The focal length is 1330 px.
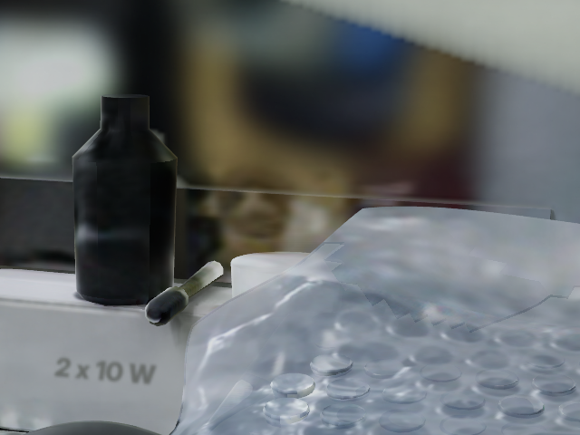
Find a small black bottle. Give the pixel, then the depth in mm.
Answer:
(108,206), 523 mm

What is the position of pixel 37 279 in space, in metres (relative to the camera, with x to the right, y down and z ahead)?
(-0.110, 0.027, 0.576)

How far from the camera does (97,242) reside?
52.8 cm

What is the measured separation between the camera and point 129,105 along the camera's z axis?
528mm

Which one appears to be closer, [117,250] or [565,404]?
[565,404]

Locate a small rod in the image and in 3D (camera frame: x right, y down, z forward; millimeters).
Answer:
[213, 272], at (-33, 23, 567)

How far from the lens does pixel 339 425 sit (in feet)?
1.34

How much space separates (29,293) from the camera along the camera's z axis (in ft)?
1.81

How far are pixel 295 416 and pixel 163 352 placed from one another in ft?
0.41

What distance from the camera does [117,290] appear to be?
530mm

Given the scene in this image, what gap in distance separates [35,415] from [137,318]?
6.4 centimetres

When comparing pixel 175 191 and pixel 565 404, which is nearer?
pixel 565 404

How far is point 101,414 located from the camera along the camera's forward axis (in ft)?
1.78

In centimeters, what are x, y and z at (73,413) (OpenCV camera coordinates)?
(-8.9, 8.1, 54.5)

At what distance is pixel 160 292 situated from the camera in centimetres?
53.8

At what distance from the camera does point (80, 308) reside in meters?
0.54

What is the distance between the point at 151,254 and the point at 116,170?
3.7 centimetres

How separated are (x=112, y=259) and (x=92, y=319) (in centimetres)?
2.7

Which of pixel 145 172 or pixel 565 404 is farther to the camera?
pixel 145 172
